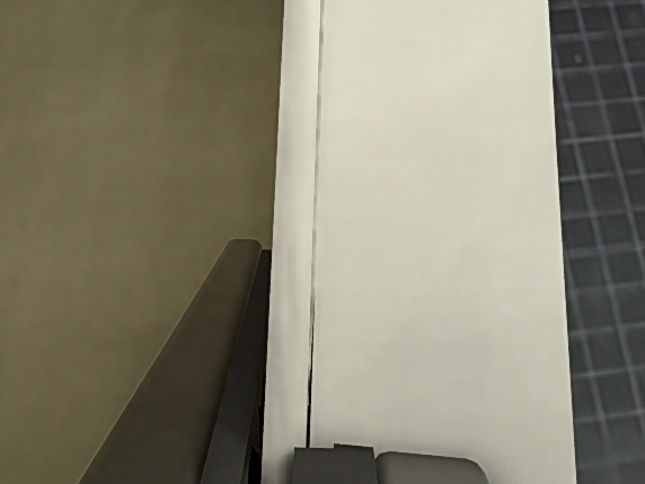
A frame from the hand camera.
- Tell me how far it is between the spot at (557, 369) and the spot at (36, 28). Use millimetres. Answer in a sentence.
- The straight-line distance between the spot at (557, 369) and the spot at (36, 28) is 142 mm.
- Please compute the straight-line distance between the spot at (467, 125) and the spot at (84, 49). Use millimetres. Answer in a sentence.
- Measured in 3D, the distance from the spot at (467, 125) to the spot at (84, 49) is 125 mm.
- between the spot at (36, 28) and the spot at (467, 125) which is further from camera
Answer in a sentence.
- When the spot at (36, 28) and the spot at (467, 125) are compared by camera distance, the farther is the spot at (36, 28).
- What's the distance from my viewpoint to the spot at (84, 49), in millimetres? Tell me briefly.
- The depth of the spot at (84, 49) is 144 mm.
- How far is the spot at (557, 369) from me, looking through this camera, in millimetres? Tell me briefly.
- The depth at the spot at (557, 369) is 35 mm.
